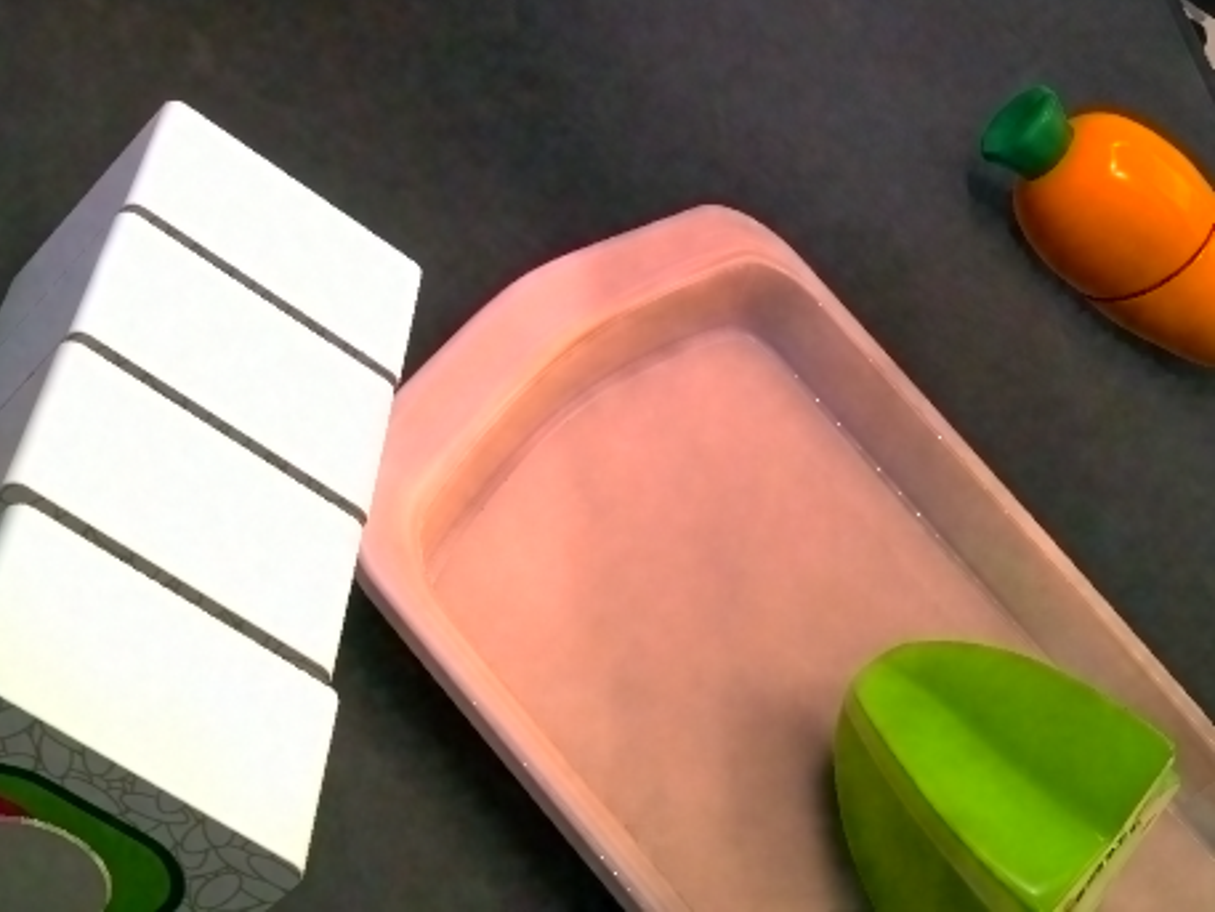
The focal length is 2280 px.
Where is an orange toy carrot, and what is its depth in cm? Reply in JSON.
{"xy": [1120, 195], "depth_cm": 48.9}
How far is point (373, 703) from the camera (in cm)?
27.7
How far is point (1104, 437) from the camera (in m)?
0.470
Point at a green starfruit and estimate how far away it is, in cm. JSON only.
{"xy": [953, 745], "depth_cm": 30.4}
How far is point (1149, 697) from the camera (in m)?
0.385
